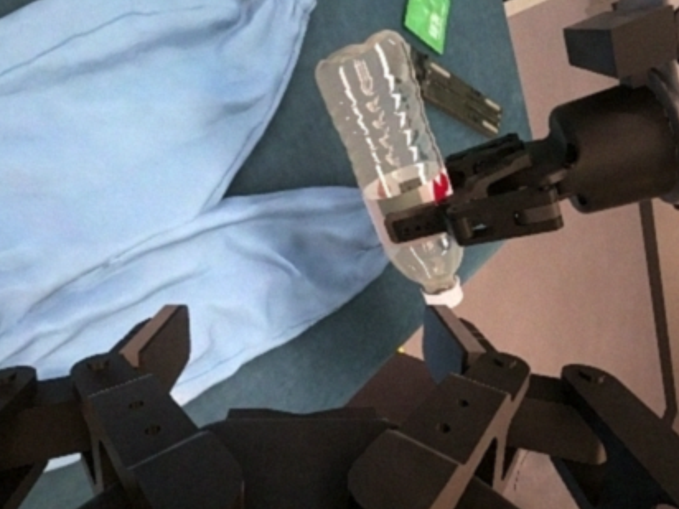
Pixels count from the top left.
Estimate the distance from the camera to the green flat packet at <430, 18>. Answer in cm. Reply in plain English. Looks like 56.5 centimeters.
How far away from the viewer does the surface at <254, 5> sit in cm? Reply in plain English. Roughly 37.6 centimeters from the viewpoint.
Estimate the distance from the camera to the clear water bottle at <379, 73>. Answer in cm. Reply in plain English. Close to 23.8 centimeters.
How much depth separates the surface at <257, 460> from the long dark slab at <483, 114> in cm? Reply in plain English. My estimate is 58.3 centimeters.
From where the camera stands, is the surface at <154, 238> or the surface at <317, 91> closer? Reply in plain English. That would be the surface at <154, 238>.
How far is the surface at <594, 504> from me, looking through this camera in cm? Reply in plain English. It's about 8.7 centimeters away.
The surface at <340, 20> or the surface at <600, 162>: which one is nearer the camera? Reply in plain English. Should be the surface at <600, 162>.
